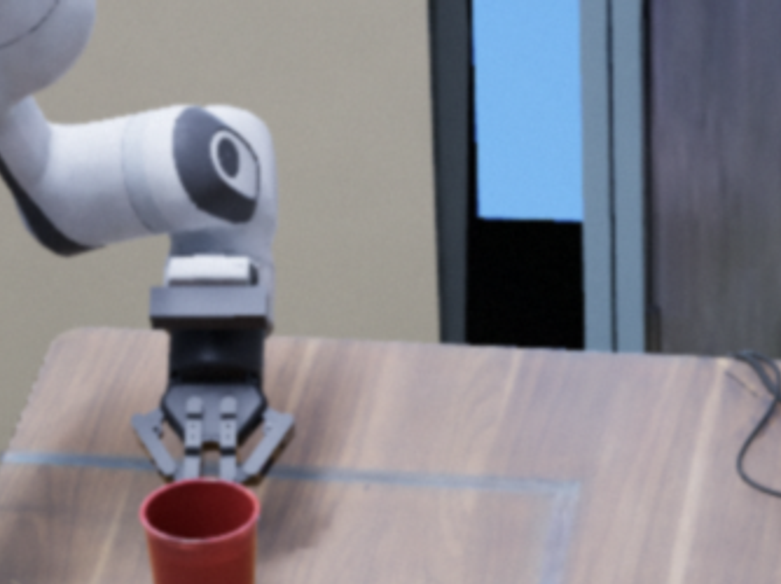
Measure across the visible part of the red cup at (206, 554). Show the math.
Real size ~ 8.0 cm
Opposite edges: (149, 554), (254, 554)
Size in pixels = 254 - 149 = 105 px
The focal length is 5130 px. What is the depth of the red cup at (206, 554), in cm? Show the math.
Distance from the camera = focal length * real size / size in pixels = 5130 * 8.0 / 105 = 390.9 cm
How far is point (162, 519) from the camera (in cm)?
392.8
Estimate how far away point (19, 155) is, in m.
3.944
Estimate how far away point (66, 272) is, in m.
5.594
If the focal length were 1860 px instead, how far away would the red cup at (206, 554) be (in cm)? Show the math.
Distance from the camera = focal length * real size / size in pixels = 1860 * 8.0 / 105 = 141.7 cm
